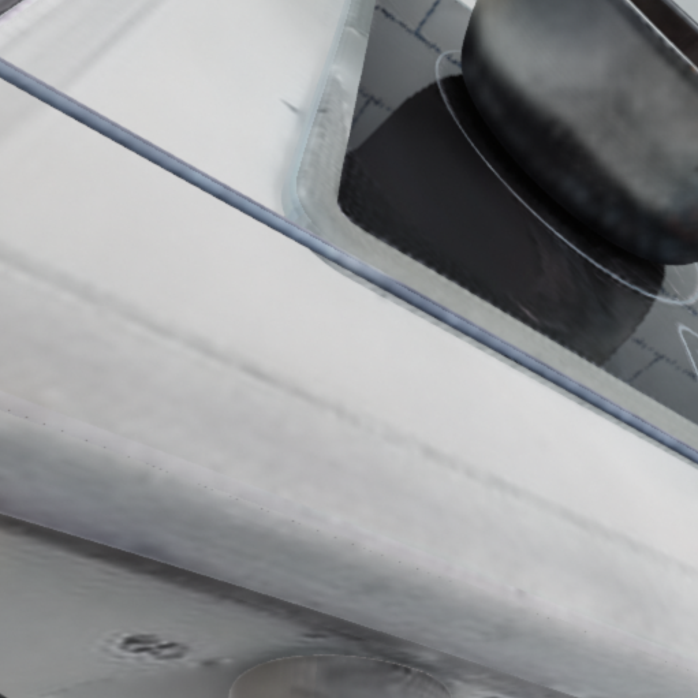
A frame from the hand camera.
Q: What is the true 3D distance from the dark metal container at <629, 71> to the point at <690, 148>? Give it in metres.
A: 0.022 meters
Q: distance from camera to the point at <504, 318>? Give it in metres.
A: The depth is 0.126 meters.
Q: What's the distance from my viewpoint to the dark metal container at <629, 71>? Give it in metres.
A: 0.141 meters or so.
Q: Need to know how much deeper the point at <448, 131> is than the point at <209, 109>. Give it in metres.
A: Looks like 0.045 meters.
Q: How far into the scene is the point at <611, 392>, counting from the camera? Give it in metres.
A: The depth is 0.132 meters.
